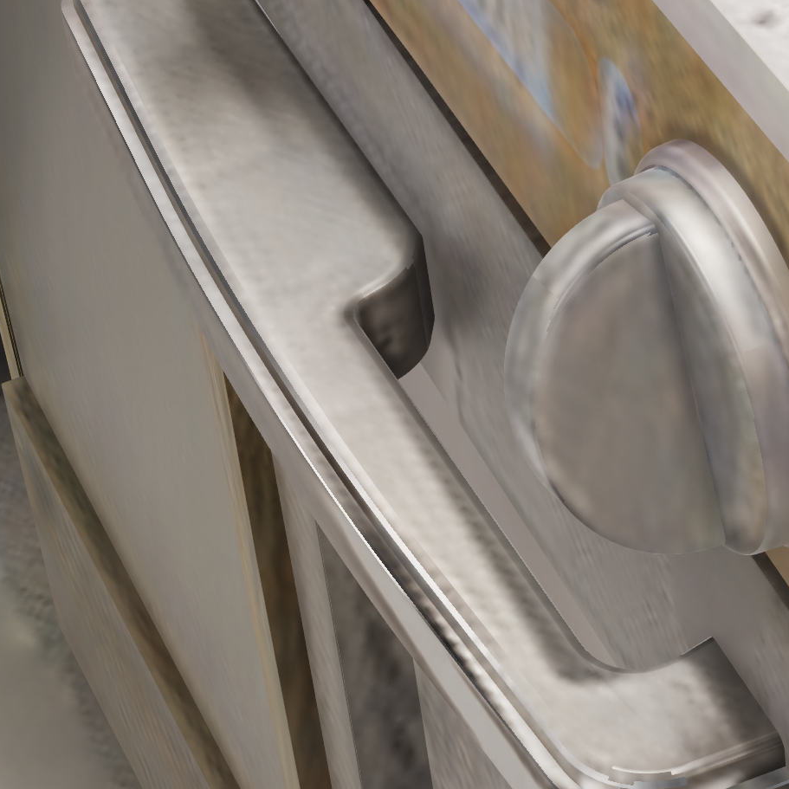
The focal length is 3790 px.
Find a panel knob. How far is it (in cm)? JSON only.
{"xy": [610, 316], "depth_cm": 48.3}
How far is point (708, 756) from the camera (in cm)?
53.9
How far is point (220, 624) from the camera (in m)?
0.985
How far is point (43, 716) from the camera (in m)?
1.234
